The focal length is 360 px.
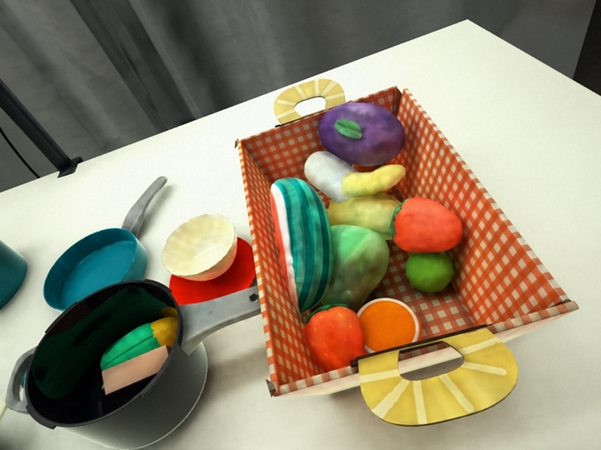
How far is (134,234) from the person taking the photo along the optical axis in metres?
0.453

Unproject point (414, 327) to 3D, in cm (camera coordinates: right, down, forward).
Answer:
(8.7, 7.8, 27.4)

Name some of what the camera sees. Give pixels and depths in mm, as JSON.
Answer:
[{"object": "dark grey pot", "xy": [141, 417], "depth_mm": 249}, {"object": "teal frying pan", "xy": [87, 276], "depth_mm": 436}, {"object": "cream bowl", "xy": [201, 255], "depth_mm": 405}, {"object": "plush strawberry", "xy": [334, 333], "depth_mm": 263}, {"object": "toy watermelon slice", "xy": [291, 210], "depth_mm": 293}, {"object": "plush lime", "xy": [421, 270], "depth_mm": 292}]

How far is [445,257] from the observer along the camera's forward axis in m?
0.294

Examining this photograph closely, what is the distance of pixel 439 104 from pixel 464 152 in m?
0.104

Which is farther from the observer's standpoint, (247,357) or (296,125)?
(296,125)

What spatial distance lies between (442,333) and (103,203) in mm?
487

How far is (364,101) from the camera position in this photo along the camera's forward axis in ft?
1.203

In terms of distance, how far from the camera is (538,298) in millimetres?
216

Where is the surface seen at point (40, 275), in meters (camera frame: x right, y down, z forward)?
(-0.335, 0.065, 0.463)

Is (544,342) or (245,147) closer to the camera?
(544,342)

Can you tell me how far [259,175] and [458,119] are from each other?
0.269m

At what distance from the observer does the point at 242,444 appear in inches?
11.07

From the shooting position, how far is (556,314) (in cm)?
19.4

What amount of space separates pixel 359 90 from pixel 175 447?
508mm

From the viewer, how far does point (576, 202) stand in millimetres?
344

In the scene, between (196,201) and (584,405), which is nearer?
(584,405)

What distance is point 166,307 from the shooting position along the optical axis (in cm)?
32.6
